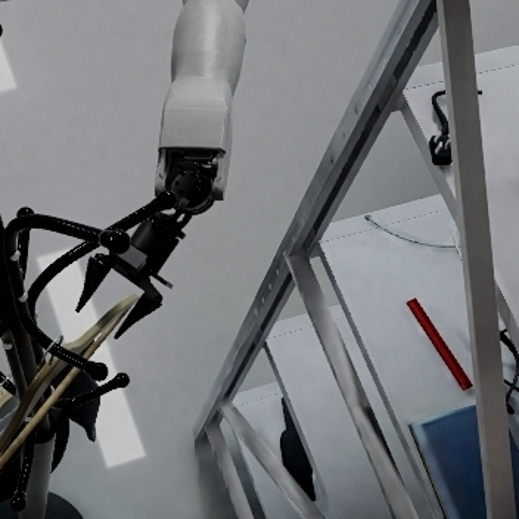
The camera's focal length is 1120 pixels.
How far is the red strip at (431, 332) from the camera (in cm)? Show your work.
Real span ≈ 16.2 cm
Edge pixels: (410, 299), (468, 388)
Span in pixels = √((468 − 410)² + (388 − 299)²) = 106 px
Distance = focal length × real span ÷ span in pixels = 1120 × 16.2 ÷ 106 = 171.2 cm
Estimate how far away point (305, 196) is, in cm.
167.4
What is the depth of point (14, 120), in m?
3.047
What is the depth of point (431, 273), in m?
1.783
